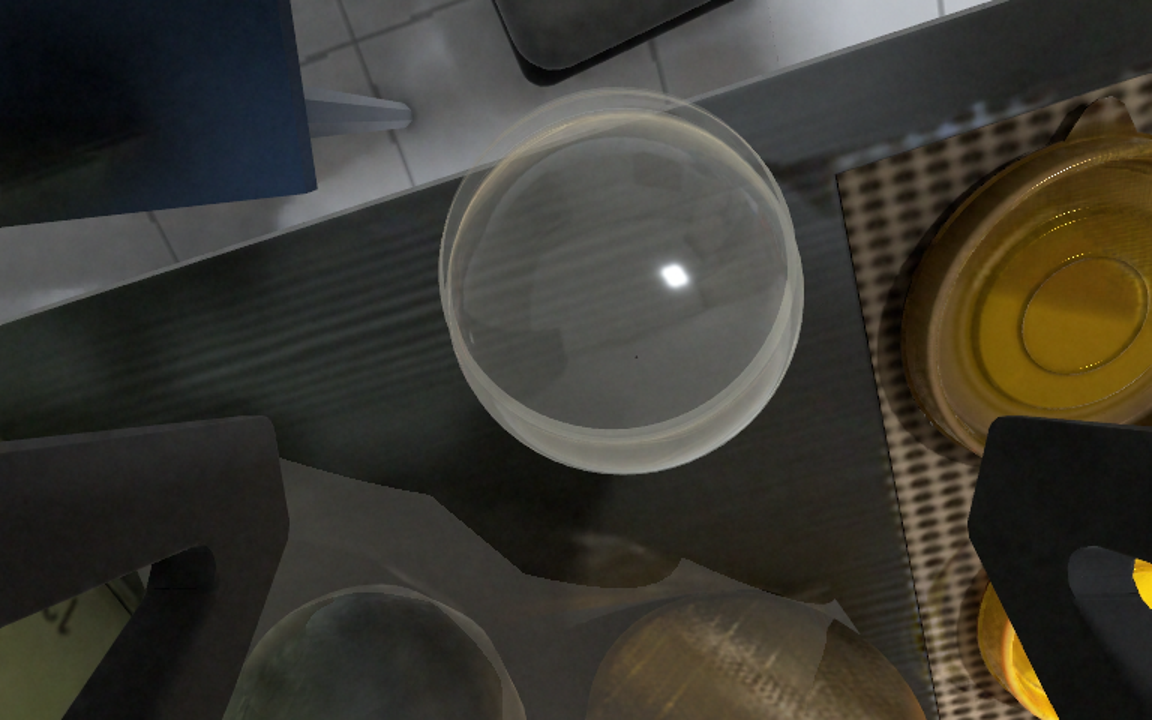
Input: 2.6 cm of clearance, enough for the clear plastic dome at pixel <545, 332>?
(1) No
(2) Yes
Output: (1) No
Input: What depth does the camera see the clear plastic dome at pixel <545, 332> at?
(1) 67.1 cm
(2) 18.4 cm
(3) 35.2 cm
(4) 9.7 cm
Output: (4) 9.7 cm
